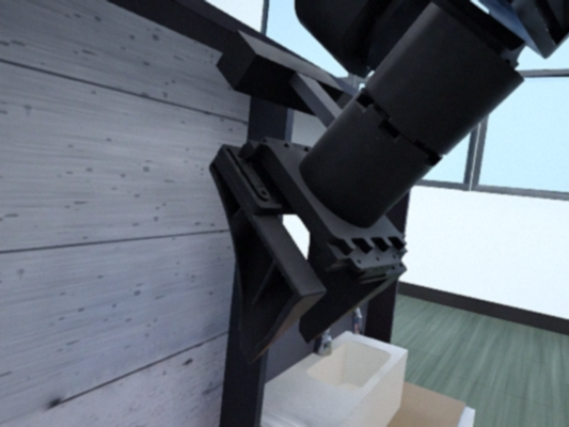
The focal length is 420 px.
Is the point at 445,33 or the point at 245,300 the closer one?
the point at 445,33

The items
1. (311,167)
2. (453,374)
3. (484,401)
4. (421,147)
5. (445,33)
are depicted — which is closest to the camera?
(445,33)

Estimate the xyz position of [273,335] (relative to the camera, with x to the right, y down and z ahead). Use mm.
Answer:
(-6, 67, 229)

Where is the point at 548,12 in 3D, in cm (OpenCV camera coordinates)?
(11.7, -9.0, 19.1)

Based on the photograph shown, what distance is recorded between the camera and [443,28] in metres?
0.183

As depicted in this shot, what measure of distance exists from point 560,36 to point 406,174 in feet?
0.326

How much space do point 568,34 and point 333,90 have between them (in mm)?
134

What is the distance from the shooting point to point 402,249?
0.866 ft

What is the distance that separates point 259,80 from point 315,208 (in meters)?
0.089

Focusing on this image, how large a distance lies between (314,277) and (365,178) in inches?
2.22

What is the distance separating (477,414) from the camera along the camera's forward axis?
157.8cm

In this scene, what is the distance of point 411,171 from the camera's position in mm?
212

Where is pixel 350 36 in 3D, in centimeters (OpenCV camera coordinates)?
(3.4, -9.1, 21.8)

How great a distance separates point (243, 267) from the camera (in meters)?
0.248

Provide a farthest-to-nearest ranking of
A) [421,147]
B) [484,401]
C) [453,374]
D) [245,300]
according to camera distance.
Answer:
[453,374], [484,401], [245,300], [421,147]

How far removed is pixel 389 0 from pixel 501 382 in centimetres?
206.9

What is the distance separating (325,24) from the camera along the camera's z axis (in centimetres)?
22.6

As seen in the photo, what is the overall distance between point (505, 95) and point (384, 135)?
5.5cm

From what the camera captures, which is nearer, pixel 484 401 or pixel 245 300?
pixel 245 300

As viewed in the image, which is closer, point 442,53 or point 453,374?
point 442,53

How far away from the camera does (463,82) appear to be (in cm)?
18.5

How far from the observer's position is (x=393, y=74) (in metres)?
0.199

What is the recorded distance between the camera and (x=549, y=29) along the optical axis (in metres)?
0.212
